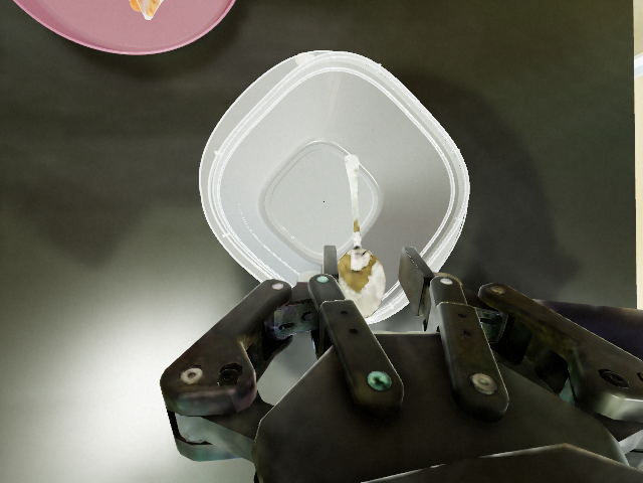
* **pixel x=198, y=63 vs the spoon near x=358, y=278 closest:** the spoon near x=358, y=278
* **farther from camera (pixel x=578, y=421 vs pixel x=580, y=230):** pixel x=580, y=230
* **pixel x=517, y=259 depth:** 32 cm
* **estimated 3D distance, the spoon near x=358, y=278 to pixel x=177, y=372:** 15 cm
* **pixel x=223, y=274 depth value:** 26 cm
